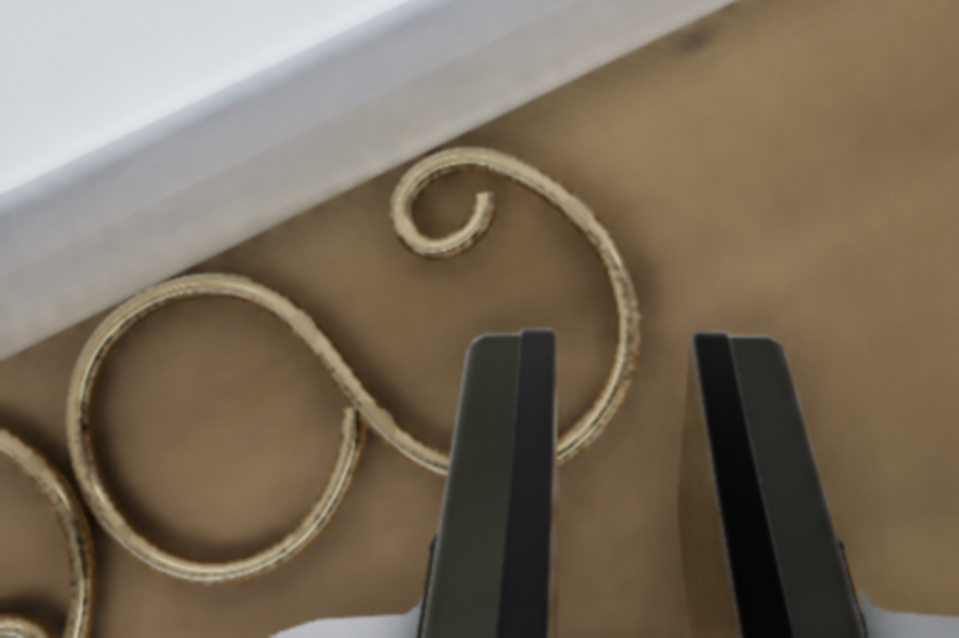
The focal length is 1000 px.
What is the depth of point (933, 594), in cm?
11.7
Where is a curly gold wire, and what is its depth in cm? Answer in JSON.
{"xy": [67, 508], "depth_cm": 11.5}
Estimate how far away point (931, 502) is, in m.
0.117
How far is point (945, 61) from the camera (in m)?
0.118
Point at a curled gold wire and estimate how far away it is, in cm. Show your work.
Pixel: (354, 447)
Endpoints: (104, 320), (319, 535)
Size in the image = √((319 − 104)² + (535 − 320)²) = 304 px
Real size ≈ 3.5 cm
Depth = focal length × real size ÷ size in the image = 1000 × 3.5 ÷ 304 = 11.5 cm
